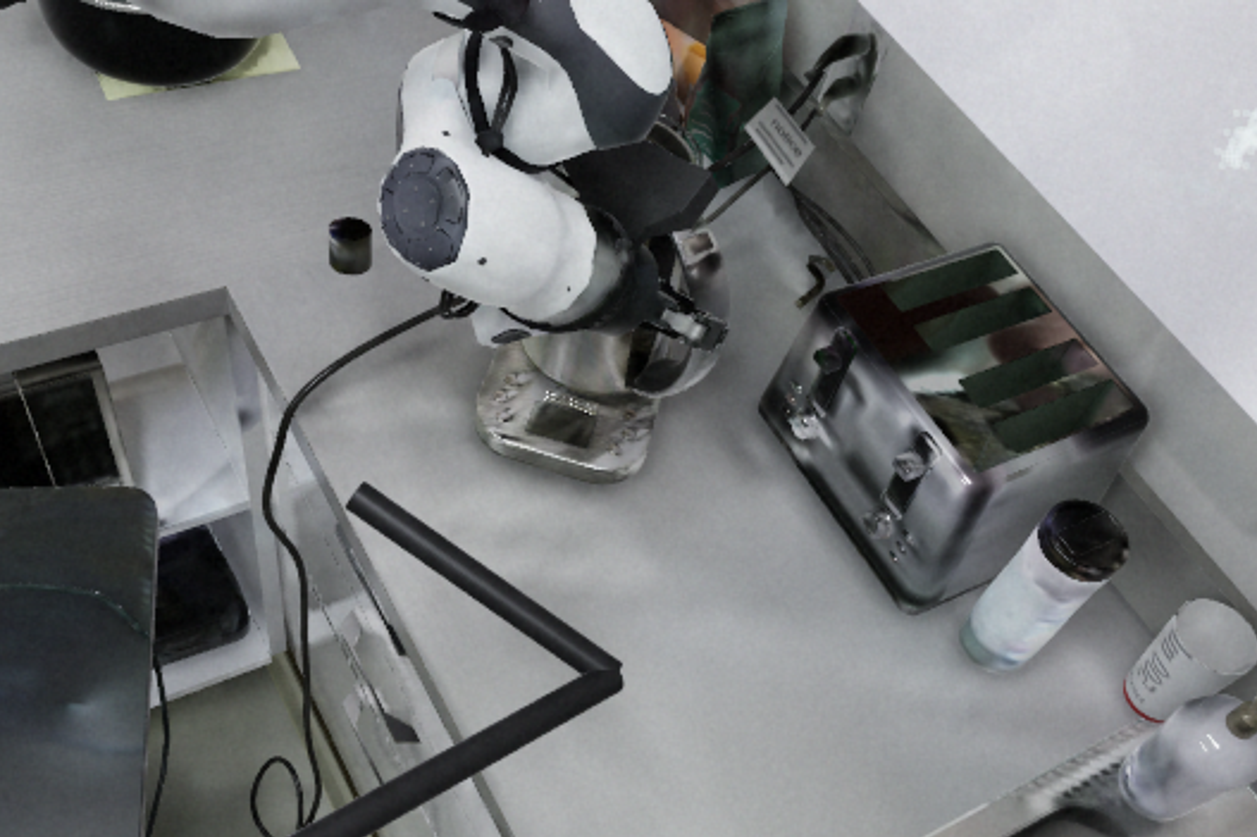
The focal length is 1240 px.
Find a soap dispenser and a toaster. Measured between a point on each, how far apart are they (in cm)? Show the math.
Soap dispenser: pixel (1231, 759), depth ≈ 96.7 cm
Toaster: pixel (929, 485), depth ≈ 103.7 cm
Offset across the image ≈ 30.8 cm
Depth offset = 103.7 − 96.7 = 7.0 cm
Distance = √(offset across the image² + depth offset²) = √(30.8² + 7.0²) = 31.6 cm
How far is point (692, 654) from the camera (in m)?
1.080
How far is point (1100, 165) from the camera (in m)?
0.657
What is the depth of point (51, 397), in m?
1.278
